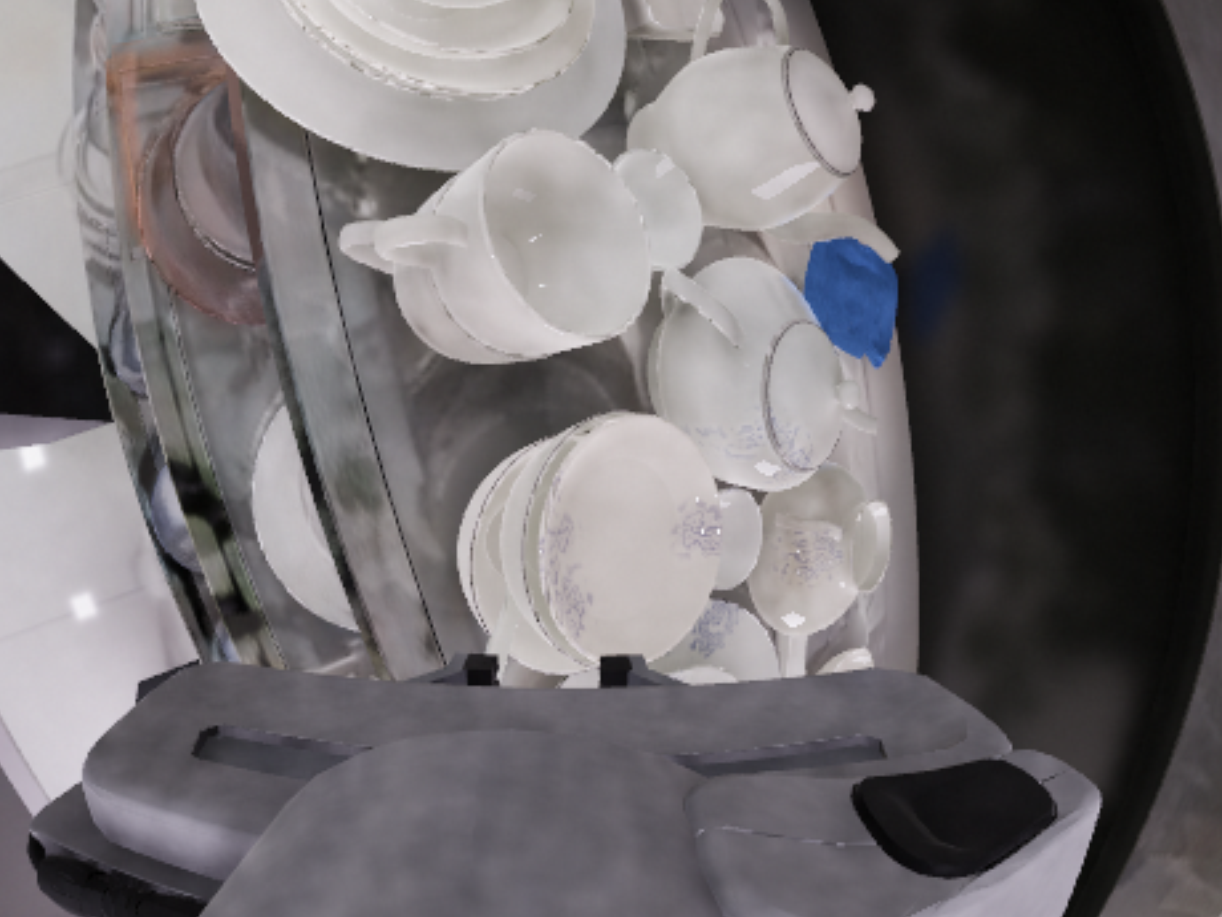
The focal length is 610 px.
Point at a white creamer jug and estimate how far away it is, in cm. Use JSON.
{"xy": [795, 572], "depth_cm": 40.7}
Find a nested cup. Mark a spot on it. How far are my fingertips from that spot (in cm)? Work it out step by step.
Where the fingertips would meet: pixel (549, 673), depth ≈ 19.6 cm
Nested cup: pixel (511, 227), depth ≈ 27.8 cm
Ahead = object depth − fingertip depth = 27.8 − 19.6 = 8.2 cm
Right of the fingertips ≈ -2.1 cm
Down from the fingertips ≈ -17.9 cm
Total distance = √(ahead² + right² + down²) = √(8.2² + (-2.1)² + (-17.9)²) = 19.8 cm
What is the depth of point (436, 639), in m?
0.312
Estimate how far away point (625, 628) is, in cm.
27.8
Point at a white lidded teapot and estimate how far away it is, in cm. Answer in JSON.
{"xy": [715, 317], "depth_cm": 29.4}
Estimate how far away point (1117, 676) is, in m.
0.467
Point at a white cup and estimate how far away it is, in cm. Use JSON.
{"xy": [426, 296], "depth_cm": 23.8}
